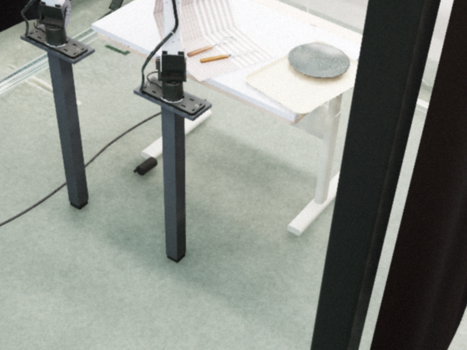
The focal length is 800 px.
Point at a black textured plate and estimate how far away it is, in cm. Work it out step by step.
Position in the image: (302, 63)
Edges: (288, 60), (349, 60)
Span in pixels = 349 − 288 = 61 px
Physical span ≈ 20.9 cm
Depth = focal length × physical span / span in pixels = 800 × 20.9 / 61 = 274.1 cm
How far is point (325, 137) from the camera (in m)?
2.938
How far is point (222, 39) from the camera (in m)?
2.698
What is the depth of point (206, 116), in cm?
349.4
